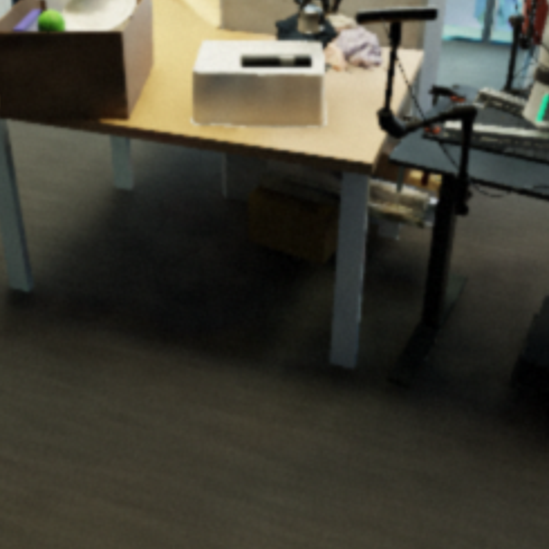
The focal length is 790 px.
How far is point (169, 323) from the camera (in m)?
2.626
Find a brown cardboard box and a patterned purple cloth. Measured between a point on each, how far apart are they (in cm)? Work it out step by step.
Brown cardboard box: pixel (34, 81), depth ≈ 223.0 cm
Patterned purple cloth: pixel (366, 54), depth ≈ 261.6 cm
Difference across the image ≈ 100.4 cm
Depth difference = 261.6 - 223.0 = 38.6 cm
Total distance = √(difference across the image² + depth difference²) = √(100.4² + 38.6²) = 107.6 cm
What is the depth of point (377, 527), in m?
1.930
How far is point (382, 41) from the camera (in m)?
2.827
